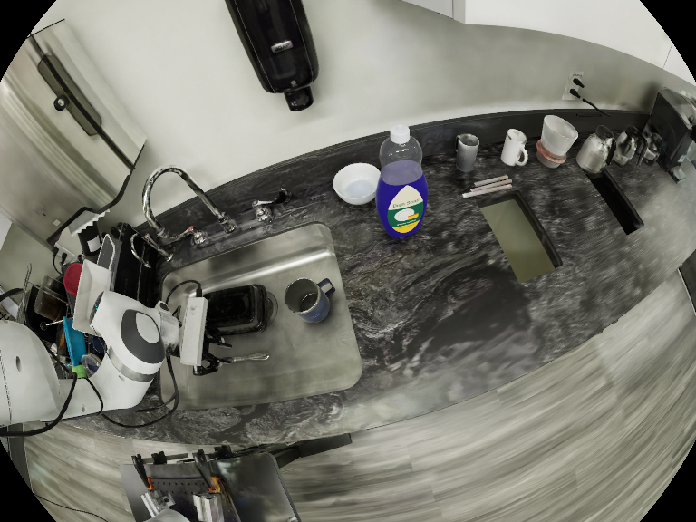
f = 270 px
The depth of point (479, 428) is 1.035 meters.
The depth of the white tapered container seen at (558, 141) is 0.515 meters.
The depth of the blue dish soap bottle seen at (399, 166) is 0.397 meters.
